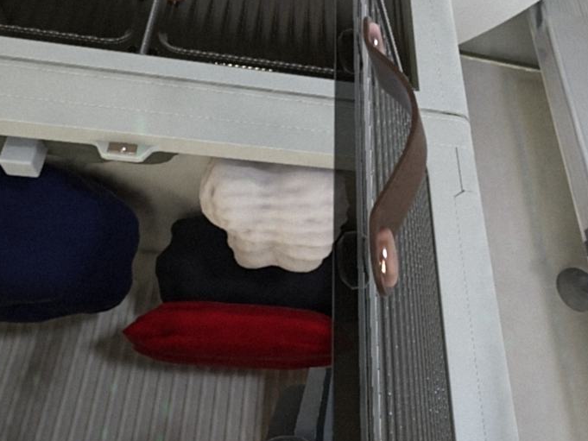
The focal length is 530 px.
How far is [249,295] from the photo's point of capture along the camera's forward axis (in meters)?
0.453

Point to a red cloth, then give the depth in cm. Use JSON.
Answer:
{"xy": [270, 336], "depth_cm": 42.2}

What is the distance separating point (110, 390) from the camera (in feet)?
1.729

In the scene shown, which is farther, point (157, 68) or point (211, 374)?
point (211, 374)

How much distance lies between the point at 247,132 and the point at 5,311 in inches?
9.43

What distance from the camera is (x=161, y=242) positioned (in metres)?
0.573

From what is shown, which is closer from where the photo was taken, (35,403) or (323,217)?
(323,217)

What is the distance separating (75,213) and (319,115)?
0.191 m

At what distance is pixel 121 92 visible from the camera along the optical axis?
0.347m

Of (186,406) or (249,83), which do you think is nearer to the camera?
(249,83)

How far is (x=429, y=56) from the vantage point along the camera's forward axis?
0.392 metres

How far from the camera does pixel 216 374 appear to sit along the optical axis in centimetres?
54.3

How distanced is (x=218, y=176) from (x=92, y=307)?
6.18 inches

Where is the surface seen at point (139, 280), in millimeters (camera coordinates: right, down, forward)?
(-157, 60, 577)

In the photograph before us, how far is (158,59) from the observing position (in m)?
0.360

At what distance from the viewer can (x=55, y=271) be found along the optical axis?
0.390 m

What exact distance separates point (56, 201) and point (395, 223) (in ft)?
1.064

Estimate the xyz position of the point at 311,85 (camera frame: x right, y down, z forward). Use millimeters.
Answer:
(13, -96, 365)
